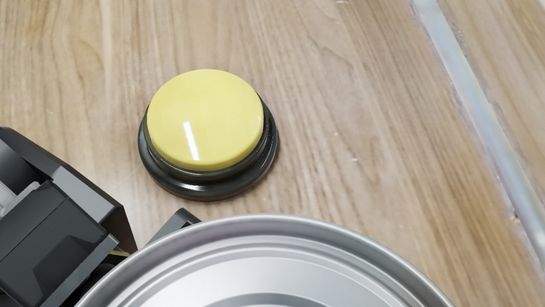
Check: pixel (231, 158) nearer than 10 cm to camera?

Nope.

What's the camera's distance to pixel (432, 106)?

38.6 cm.

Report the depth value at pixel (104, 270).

14.1 cm.

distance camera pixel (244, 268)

8.6 cm.

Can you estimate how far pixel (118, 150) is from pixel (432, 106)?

21.4 cm.

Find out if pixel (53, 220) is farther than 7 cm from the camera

Yep.

